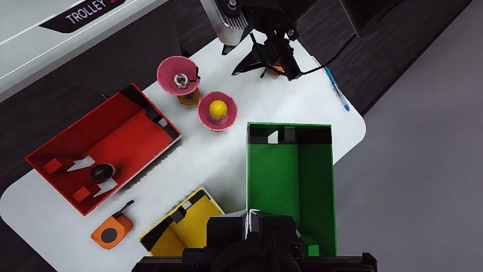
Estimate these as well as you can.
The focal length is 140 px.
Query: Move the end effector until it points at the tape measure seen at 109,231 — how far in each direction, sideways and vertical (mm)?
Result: left by 248, down by 65
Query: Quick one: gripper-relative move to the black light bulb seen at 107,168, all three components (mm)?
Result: left by 241, up by 50, forward by 49
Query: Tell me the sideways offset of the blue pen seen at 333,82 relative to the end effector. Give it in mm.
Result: right by 246
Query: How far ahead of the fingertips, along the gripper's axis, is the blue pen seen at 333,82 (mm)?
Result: 179
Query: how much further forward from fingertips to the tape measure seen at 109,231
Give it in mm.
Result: 69
